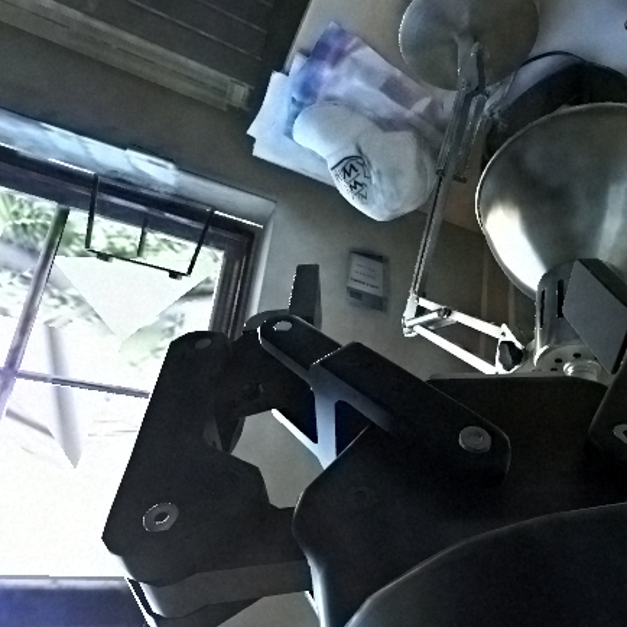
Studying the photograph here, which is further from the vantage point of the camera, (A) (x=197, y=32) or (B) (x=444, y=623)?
(A) (x=197, y=32)

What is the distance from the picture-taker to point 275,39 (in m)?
1.19

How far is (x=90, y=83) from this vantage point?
101.2 centimetres

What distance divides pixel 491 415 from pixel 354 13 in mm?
672

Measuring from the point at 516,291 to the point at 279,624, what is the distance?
853mm

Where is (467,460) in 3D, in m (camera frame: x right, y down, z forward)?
(0.025, 0.023, 0.069)

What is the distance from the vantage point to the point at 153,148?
3.360 feet

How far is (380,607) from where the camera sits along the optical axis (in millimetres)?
46

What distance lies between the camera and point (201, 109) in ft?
3.55

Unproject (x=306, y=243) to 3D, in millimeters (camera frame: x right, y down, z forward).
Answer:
(6, -157, 1092)

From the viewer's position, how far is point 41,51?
995 mm

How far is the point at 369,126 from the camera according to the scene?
776 mm

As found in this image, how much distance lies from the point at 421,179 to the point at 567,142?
515mm

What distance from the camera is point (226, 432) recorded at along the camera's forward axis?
0.12 metres

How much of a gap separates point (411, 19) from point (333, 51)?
5.41 inches

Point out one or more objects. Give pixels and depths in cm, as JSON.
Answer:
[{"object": "silver desk lamp", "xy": [582, 163], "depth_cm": 26.8}, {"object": "purple patterned bag", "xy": [321, 80], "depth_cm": 72.3}, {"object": "white cap", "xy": [377, 149], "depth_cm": 77.3}]
